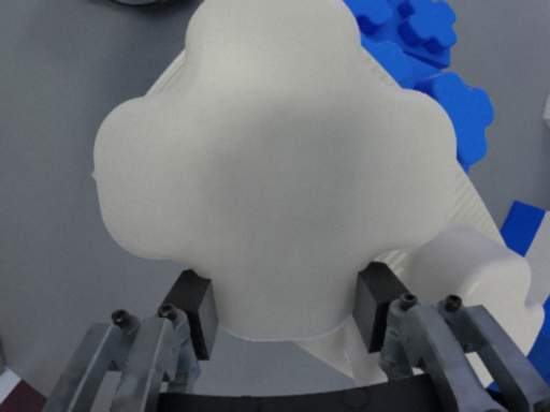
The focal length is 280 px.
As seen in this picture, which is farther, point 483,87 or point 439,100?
point 483,87

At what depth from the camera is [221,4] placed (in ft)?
0.23

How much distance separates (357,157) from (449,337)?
2.26 inches

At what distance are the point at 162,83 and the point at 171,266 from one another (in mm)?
689

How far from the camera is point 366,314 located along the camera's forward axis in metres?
0.08

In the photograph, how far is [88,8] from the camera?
1.781 feet

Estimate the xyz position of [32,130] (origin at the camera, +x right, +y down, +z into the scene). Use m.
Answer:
(-0.776, -0.243, 0.624)

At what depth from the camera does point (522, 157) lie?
0.66m

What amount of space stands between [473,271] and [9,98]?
3.921ft

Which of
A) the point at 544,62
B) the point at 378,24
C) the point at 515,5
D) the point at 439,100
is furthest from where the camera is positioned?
the point at 544,62

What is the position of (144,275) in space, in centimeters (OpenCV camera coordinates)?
(-38.3, 20.3, 73.5)

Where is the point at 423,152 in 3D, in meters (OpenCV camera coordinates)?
(0.049, -0.018, 0.082)

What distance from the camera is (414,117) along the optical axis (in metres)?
0.08

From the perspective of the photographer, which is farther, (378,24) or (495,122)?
(495,122)

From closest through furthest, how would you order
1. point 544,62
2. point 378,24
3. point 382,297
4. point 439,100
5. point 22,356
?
point 382,297
point 439,100
point 378,24
point 544,62
point 22,356

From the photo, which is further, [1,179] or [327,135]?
[1,179]

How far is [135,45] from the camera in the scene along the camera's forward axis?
1.918 feet

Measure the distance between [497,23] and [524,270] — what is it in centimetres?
99.3

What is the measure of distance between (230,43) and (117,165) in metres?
0.05

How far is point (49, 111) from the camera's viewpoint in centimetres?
61.3

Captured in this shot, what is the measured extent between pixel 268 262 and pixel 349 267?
1.10 inches

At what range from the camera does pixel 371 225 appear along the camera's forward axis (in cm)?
8.7

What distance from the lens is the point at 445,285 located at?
11.1cm
